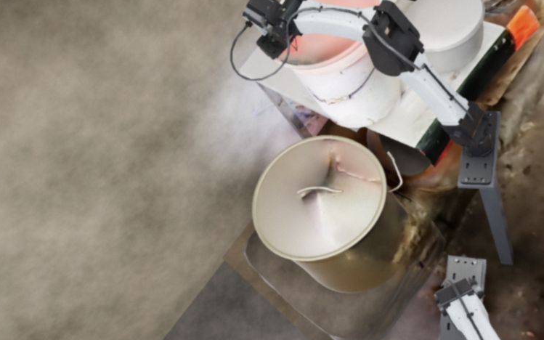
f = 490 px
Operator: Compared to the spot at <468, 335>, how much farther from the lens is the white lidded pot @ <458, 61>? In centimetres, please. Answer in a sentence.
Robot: The offset in depth of the white lidded pot @ <458, 61> relative to the spot at <468, 335> is 63 centimeters.
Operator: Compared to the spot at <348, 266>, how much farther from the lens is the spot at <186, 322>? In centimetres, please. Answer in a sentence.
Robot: The offset in depth of the spot at <186, 322> relative to the spot at <348, 266> is 93 centimeters.
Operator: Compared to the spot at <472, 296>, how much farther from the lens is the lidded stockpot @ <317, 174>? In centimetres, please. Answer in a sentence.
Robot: The offset in depth of the lidded stockpot @ <317, 174> relative to the spot at <472, 296> is 65 centimeters.
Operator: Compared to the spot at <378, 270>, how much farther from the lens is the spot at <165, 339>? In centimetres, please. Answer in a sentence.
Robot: The offset in depth of the spot at <165, 339> relative to the spot at <378, 270> is 85 centimeters.
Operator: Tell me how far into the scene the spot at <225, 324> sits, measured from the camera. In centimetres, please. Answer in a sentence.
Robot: Along the camera's viewing axis, the spot at <225, 324> is 236 centimeters out.
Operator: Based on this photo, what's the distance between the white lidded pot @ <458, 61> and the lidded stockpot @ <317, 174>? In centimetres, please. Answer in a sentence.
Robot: The real-world distance between the white lidded pot @ <458, 61> and the lidded stockpot @ <317, 174> is approximately 54 centimeters.
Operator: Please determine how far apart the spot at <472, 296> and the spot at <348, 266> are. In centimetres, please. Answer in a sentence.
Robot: Measured point to point, the spot at <472, 296> and the spot at <348, 266> are 64 centimeters apart.
